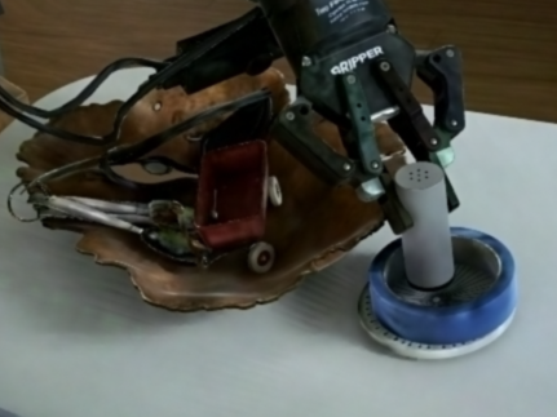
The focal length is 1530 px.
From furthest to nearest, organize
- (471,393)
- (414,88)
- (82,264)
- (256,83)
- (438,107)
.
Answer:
1. (414,88)
2. (256,83)
3. (82,264)
4. (438,107)
5. (471,393)

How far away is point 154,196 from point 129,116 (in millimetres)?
89

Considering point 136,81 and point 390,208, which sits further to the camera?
point 136,81

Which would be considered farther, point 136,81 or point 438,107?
point 136,81

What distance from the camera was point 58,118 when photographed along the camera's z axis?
3.905 ft

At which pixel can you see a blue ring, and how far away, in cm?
[477,254], 102.3 cm

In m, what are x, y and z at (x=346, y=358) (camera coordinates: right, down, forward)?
(0.044, 0.097, 0.990)

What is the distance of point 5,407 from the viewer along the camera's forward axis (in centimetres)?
99.7

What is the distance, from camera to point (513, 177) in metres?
1.13

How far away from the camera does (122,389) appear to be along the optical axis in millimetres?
996

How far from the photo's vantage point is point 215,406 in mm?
970

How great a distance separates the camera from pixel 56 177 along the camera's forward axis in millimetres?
1120

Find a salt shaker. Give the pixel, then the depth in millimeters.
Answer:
(423, 181), 958 millimeters

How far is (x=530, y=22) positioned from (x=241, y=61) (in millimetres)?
1813

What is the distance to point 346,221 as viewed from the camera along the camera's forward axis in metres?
1.05

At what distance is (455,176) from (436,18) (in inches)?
68.93

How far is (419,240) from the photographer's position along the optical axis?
97.5 centimetres

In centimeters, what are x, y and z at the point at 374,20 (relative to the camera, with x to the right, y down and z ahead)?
(6.1, -12.0, 96.8)

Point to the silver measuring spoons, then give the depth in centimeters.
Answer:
(111, 213), 108.9 centimeters

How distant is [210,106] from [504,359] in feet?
1.14
